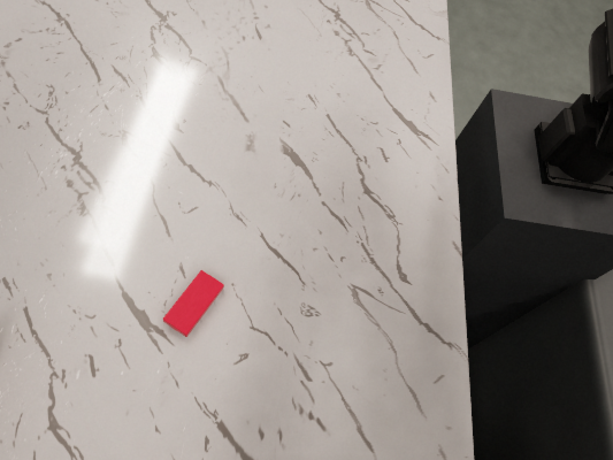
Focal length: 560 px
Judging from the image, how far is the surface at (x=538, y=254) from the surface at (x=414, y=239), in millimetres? 155 mm
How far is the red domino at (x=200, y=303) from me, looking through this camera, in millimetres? 382 mm
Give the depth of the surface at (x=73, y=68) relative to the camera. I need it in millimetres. 458 mm
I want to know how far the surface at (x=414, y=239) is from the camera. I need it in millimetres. 440 mm
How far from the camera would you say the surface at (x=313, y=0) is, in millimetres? 541 mm
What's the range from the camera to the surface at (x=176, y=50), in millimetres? 485 mm
